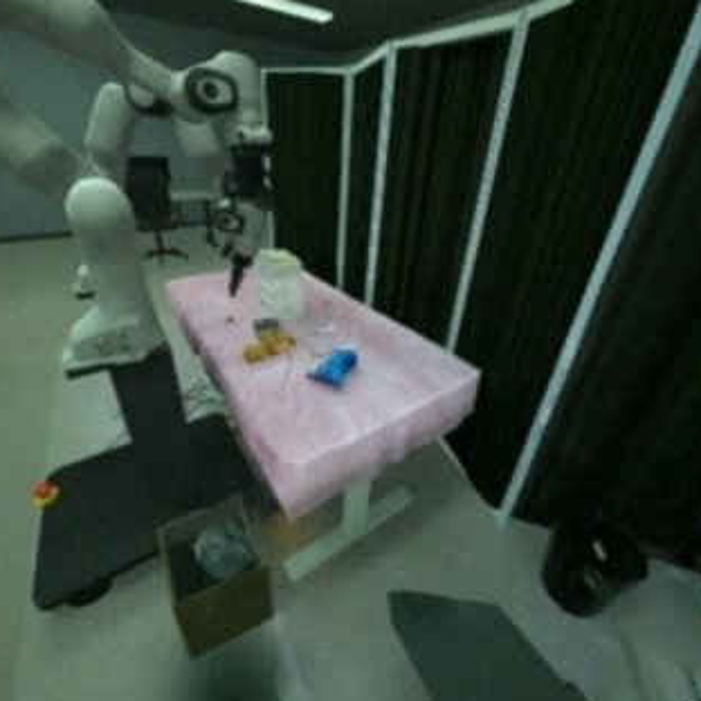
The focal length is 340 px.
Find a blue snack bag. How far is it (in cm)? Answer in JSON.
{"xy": [329, 371], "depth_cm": 100.5}
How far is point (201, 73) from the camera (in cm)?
69.0
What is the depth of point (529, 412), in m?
1.16
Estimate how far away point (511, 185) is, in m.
1.14
